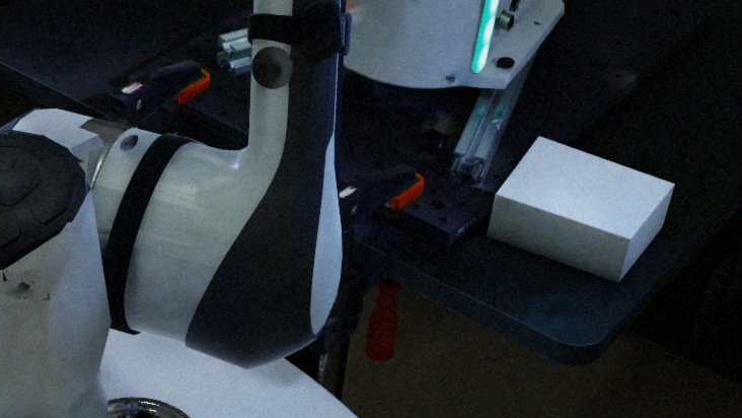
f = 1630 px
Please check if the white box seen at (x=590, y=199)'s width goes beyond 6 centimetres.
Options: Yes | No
Yes
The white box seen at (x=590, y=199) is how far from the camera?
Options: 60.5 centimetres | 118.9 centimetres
118.9 centimetres
